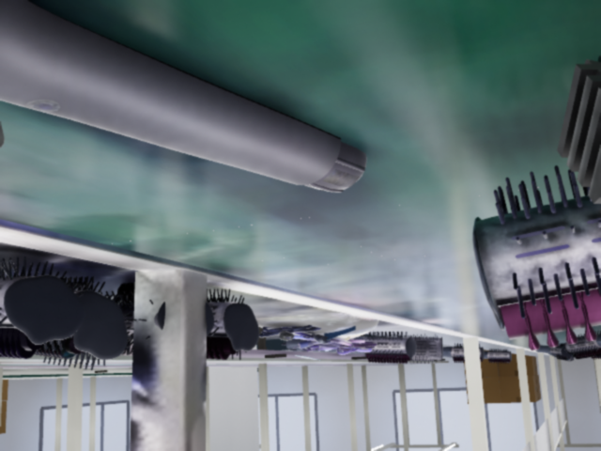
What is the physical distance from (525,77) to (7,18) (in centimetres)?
19.2

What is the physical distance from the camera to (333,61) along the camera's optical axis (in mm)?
260

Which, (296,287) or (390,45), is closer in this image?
(390,45)

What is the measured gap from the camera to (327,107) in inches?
12.01

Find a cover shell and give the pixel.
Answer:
[115, 72]

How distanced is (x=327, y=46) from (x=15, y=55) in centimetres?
10.3

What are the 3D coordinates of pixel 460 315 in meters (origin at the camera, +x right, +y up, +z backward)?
(0.344, -0.193, -1.510)

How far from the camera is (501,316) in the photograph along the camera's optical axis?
1.126 ft

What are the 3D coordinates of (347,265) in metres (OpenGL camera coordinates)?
(0.051, -0.043, -0.750)

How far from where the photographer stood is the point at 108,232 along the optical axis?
1.759 feet

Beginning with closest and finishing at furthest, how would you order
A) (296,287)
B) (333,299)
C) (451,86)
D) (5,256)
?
(451,86) → (5,256) → (296,287) → (333,299)

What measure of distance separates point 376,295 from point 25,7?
2.897ft

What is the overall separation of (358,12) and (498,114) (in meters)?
0.121

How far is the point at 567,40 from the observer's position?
0.827 ft

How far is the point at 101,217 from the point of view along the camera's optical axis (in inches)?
19.18

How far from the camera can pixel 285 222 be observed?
0.527 m

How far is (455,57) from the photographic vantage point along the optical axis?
0.859 feet

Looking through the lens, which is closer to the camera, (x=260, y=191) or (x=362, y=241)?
(x=260, y=191)
